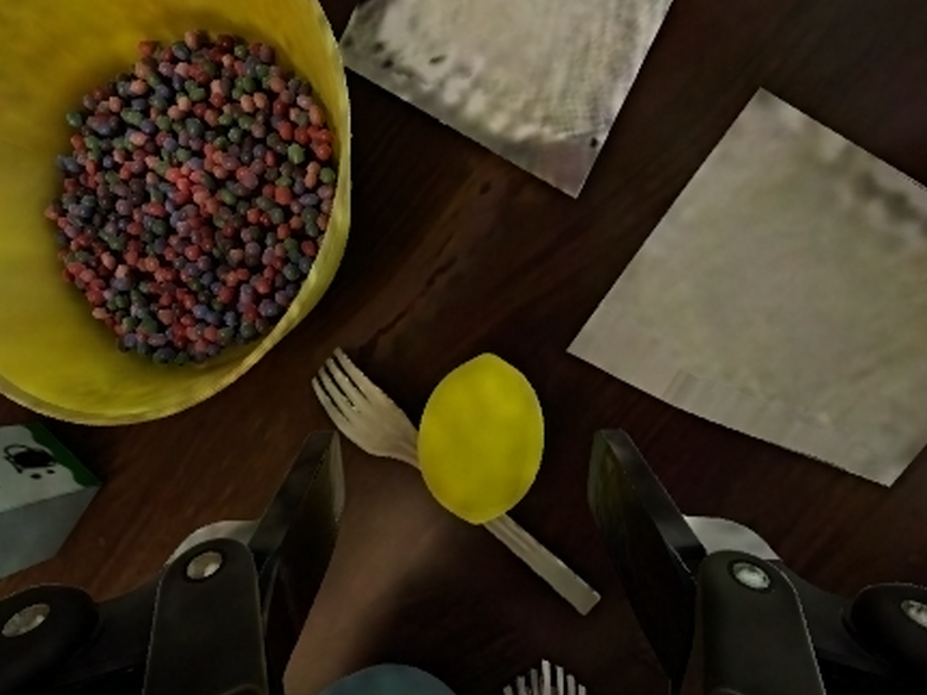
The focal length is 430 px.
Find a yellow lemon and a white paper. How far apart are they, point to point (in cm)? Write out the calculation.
Yellow lemon: pixel (478, 440), depth ≈ 14.1 cm
White paper: pixel (885, 323), depth ≈ 15.8 cm
Offset in the image plane ≈ 15.4 cm
Depth offset = 15.8 − 14.1 = 1.7 cm
Distance = √(offset in the image plane² + depth offset²) = √(15.4² + 1.7²) = 15.5 cm
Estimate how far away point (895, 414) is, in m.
0.157
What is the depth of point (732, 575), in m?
0.060
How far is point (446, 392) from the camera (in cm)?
15.2
